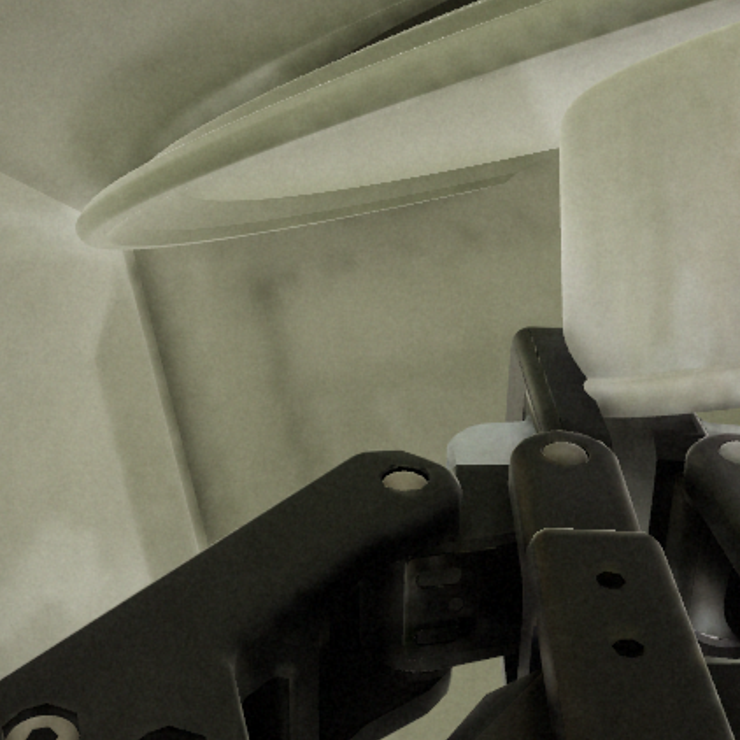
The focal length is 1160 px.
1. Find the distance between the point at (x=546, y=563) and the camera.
4.0in
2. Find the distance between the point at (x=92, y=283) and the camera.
10.1in
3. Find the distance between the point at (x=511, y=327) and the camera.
15.0in
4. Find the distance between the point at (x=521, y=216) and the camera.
14.8in
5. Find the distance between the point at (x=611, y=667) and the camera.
3.5in
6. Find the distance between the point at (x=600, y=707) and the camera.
3.3in
